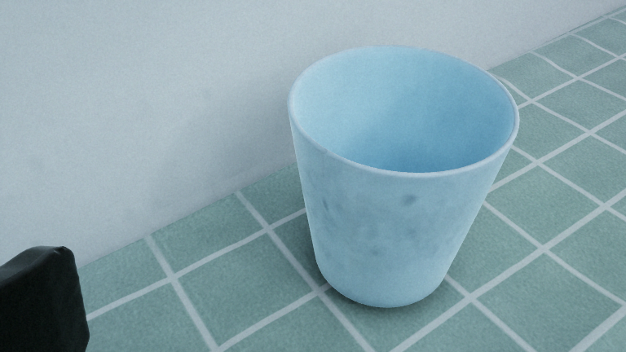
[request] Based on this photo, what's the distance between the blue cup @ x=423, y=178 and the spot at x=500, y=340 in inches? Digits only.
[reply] 3.5
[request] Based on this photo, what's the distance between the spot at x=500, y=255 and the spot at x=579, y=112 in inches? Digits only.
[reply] 5.2
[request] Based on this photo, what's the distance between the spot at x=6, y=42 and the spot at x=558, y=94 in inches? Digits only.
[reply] 11.6
